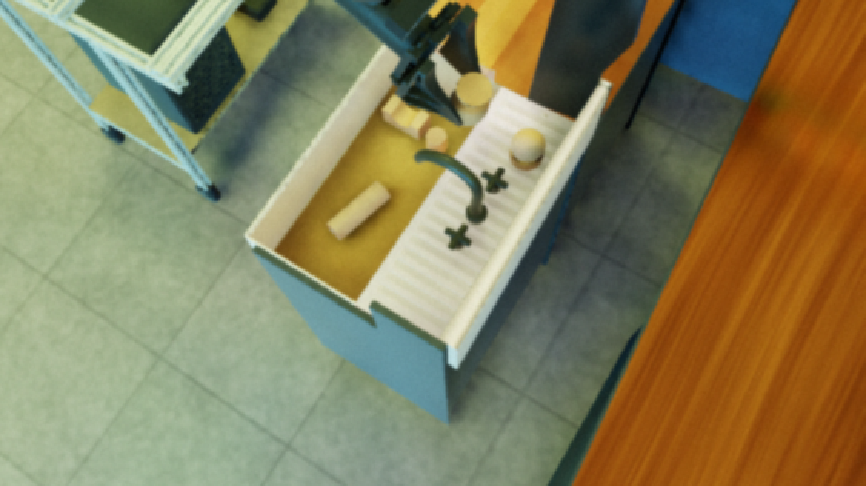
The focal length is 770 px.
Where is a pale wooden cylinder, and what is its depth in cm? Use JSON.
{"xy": [363, 206], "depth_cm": 101.1}
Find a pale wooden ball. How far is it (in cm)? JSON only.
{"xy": [528, 148], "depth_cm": 89.8}
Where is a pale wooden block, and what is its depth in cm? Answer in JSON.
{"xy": [420, 122], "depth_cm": 104.3}
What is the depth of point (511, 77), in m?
0.983
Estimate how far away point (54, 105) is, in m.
1.686
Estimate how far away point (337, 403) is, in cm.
139.9
